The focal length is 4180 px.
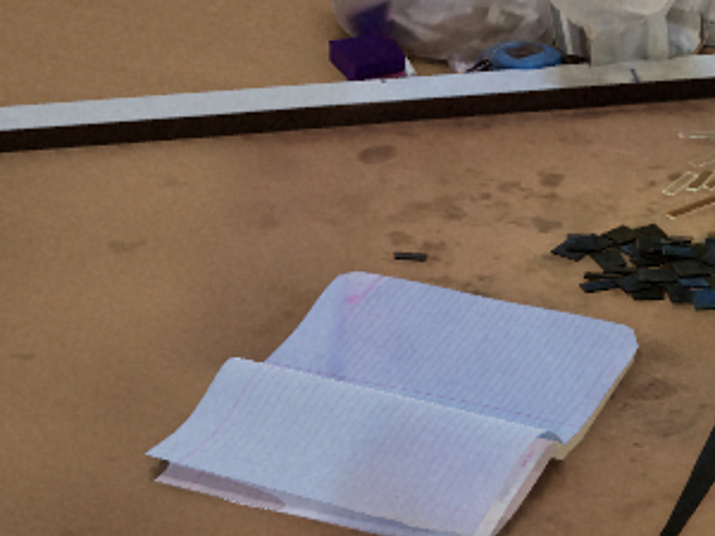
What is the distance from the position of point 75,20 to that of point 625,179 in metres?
0.658

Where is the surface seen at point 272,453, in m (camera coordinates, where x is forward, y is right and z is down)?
(3.494, -0.071, 0.155)

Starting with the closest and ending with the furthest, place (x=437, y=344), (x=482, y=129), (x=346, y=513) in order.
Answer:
(x=346, y=513)
(x=437, y=344)
(x=482, y=129)

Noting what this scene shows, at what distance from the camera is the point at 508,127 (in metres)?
4.056

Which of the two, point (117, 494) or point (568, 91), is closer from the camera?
point (117, 494)

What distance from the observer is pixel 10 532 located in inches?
134.77

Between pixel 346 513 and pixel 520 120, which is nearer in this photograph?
pixel 346 513

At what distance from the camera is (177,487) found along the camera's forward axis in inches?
137.04

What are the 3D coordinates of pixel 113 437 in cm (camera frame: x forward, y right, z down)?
(355.4, -20.7, 14.4)

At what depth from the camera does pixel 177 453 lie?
349.6cm

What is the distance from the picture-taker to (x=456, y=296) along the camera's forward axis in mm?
3735

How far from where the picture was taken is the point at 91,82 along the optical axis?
4.158 meters

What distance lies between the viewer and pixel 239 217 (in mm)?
3900

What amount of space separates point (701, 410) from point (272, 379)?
1.208 ft

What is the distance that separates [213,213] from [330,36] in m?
0.395

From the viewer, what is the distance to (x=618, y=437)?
3.540 m

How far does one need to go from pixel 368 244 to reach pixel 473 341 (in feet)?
0.731
